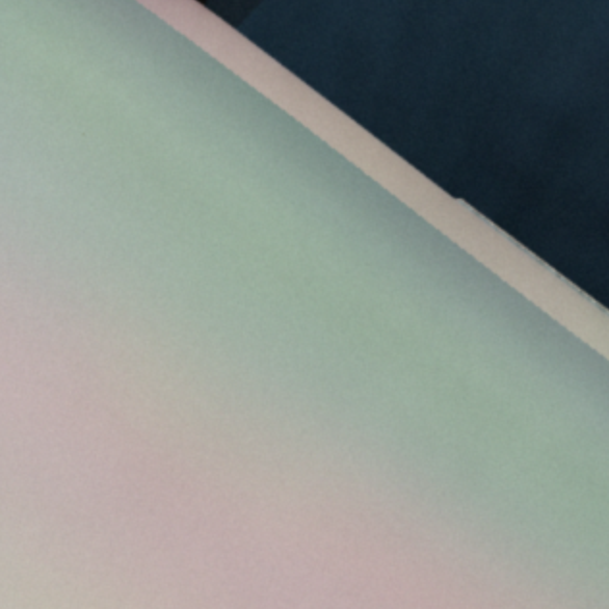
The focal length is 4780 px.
Question: Compute the depth of the point at 189,500 in camera coordinates.
Answer: 43.6 cm

Question: Guess how far the point at 556,143 is from the lens.
Answer: 56.1 cm

Question: Give the 3D distance separating the point at 446,33 and the point at 189,500.
Answer: 13.9 cm

Question: Where along the depth axis is the point at 201,540, counting from the camera?
Answer: 43.5 cm

Question: Depth of the point at 359,10 from the viewer?
Answer: 56.4 cm

Question: From this vantage point, how far off is the point at 527,137?
Answer: 56.1 cm

